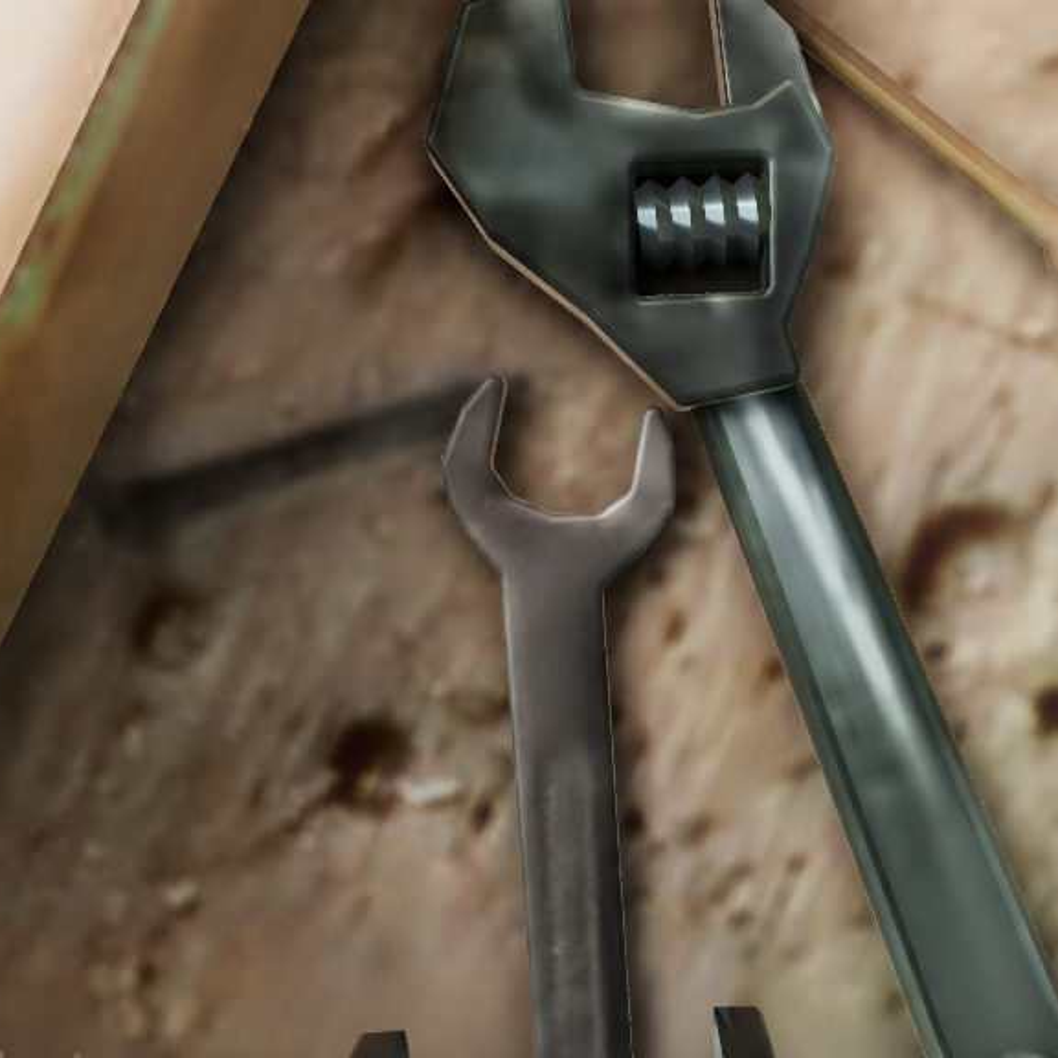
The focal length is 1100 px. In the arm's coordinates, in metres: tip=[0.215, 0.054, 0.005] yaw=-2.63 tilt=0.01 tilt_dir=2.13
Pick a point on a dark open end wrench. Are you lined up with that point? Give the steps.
Dark open end wrench: at (577, 902)
Spot straight below the gripper: (570, 1024)
Gap right in the picture ≈ 0.003 m
Gap up in the picture ≈ 0.019 m
Picture right, in the arm's axes = (cos(yaw), sin(yaw)) = (cos(-2.63), sin(-2.63)) = (-0.872, -0.490)
Picture up, in the arm's axes = (-sin(yaw), cos(yaw)) = (0.490, -0.872)
Move = gap right × picture right + gap up × picture up = 0.003 × (-0.872, -0.490) + 0.019 × (0.490, -0.872) = (0.007, -0.018) m
Target = tip + move = (0.215, 0.054) + (0.007, -0.018) = (0.222, 0.036) m
Length of the move = √(0.007² + (-0.018)²) = 0.019 m
Lined up (within 0.02 m)? 0.019 < 0.02, so yes
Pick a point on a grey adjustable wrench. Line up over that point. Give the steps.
Grey adjustable wrench: at (509, 131)
Spot straight below the gripper: (570, 1024)
Gap right in the picture ≈ 0.001 m
Gap up in the picture ≈ 0.137 m
Picture right, in the arm's axes = (cos(yaw), sin(yaw)) = (cos(-2.63), sin(-2.63)) = (-0.872, -0.490)
Picture up, in the arm's axes = (-sin(yaw), cos(yaw)) = (0.490, -0.872)
Move = gap right × picture right + gap up × picture up = 0.001 × (-0.872, -0.490) + 0.137 × (0.490, -0.872) = (0.066, -0.120) m
Target = tip + move = (0.215, 0.054) + (0.066, -0.120) = (0.281, -0.066) m
Length of the move = √(0.066² + (-0.120)²) = 0.137 m
Already lined up (within 0.02 m)? 0.137 ≥ 0.02, so no
